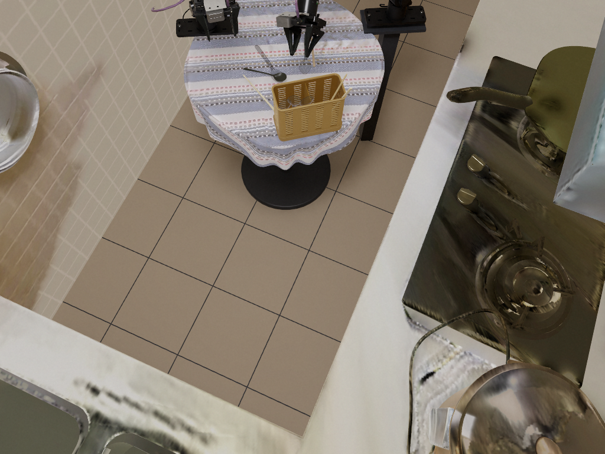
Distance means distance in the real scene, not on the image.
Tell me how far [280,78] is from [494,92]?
65.5 cm

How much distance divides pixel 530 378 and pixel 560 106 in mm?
681

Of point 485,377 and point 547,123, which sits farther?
point 547,123

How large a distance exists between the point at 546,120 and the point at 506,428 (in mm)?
734

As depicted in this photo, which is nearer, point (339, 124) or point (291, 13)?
point (291, 13)

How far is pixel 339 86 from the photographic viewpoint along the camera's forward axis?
140.2 centimetres

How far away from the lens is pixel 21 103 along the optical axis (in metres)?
1.373

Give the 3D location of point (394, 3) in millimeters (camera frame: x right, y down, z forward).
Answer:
(285, -692, 1565)

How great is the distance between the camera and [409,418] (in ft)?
3.668

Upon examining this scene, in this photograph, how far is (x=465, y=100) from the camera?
4.060 ft

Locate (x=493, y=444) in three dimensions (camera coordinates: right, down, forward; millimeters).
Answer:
(333, 378, 879)

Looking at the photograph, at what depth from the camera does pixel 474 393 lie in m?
0.934

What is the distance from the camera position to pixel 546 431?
2.883ft

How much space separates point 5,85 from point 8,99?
0.044m

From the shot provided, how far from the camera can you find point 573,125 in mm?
1216

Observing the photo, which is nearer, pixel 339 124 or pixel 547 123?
pixel 547 123

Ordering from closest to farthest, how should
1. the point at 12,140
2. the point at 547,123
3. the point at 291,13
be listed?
the point at 547,123 < the point at 291,13 < the point at 12,140

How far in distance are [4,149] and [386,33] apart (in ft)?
3.996

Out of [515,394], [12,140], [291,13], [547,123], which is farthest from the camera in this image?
[12,140]

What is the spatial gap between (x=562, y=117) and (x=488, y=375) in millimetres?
666

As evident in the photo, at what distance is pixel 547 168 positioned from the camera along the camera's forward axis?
1325 millimetres

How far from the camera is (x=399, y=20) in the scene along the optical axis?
1.648m

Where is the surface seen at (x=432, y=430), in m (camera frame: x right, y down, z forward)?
(0.270, 0.420, 1.045)
